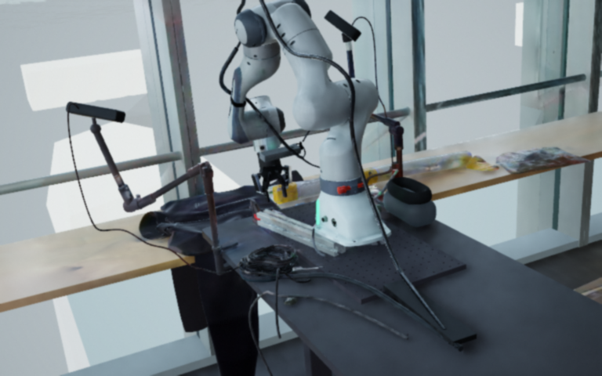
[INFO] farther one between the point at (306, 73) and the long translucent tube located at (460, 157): the long translucent tube located at (460, 157)
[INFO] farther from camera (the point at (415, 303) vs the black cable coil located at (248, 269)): the black cable coil located at (248, 269)
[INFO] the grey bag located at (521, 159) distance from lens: 2.73 m
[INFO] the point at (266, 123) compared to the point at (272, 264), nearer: the point at (272, 264)
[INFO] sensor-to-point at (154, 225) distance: 2.39 m
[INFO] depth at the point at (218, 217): 2.41 m
